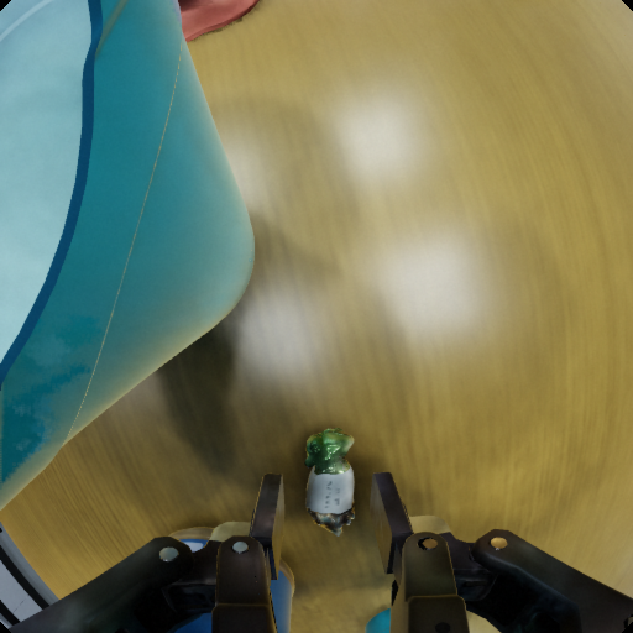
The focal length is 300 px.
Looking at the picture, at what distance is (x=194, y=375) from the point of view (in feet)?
0.368

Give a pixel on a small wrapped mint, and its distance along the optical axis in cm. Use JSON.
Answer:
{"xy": [327, 444], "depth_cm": 10.5}

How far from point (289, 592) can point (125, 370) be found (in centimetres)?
14.6

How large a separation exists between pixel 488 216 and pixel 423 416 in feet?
0.287

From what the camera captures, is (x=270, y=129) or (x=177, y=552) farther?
(x=270, y=129)

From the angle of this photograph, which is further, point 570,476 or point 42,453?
point 570,476

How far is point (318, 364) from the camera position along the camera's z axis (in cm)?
11.2

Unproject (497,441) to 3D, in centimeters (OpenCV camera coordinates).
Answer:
(8.5, 5.9, 11.5)

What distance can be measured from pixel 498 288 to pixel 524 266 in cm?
1.8

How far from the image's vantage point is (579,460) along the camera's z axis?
118 mm

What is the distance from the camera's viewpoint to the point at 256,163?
4.19 inches

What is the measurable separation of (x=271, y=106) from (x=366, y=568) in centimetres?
22.6

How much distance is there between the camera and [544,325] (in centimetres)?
11.2

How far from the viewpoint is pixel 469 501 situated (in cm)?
11.8

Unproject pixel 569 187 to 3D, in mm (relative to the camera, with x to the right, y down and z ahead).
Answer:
(129, -66, 107)

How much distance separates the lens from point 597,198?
0.107 meters

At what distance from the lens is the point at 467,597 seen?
0.051 m
